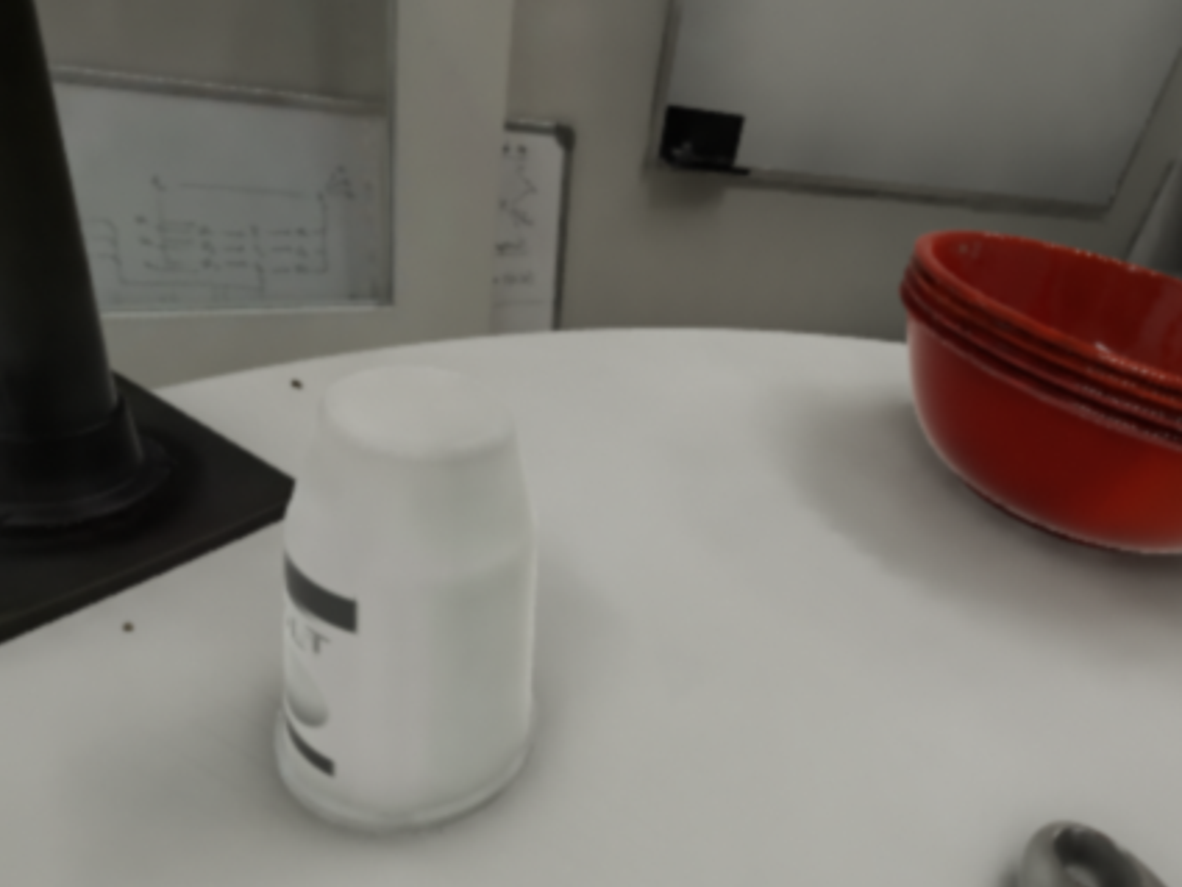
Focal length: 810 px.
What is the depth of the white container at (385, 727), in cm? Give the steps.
True span: about 7.8 cm
Opposite edges: (406, 367), (406, 834)
Span in the image = 834 - 367 = 467 px
Distance from the camera = focal length * true span / span in the image = 810 * 7.8 / 467 = 13.5 cm
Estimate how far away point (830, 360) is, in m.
0.38
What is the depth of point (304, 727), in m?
0.13
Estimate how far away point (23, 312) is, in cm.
15.4
